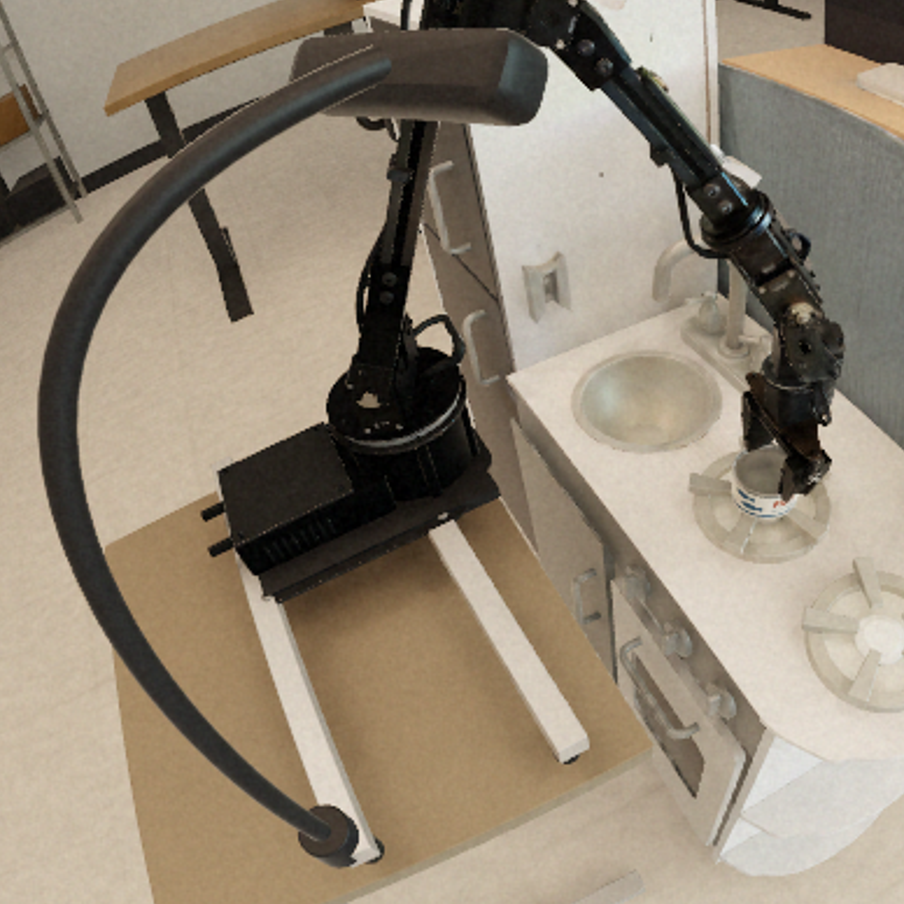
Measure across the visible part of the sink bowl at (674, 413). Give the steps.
Real span: about 16.2 cm
Opposite edges: (570, 401), (722, 401)
Span in the image = 722 - 570 = 152 px
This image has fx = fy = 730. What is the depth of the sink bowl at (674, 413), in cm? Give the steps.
Distance = focal length * real span / span in the image = 730 * 16.2 / 152 = 77.8 cm
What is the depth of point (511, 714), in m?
0.473
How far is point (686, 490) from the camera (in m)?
0.681
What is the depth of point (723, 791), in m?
0.682
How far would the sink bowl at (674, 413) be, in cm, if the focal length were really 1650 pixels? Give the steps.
Distance = focal length * real span / span in the image = 1650 * 16.2 / 152 = 175.9 cm
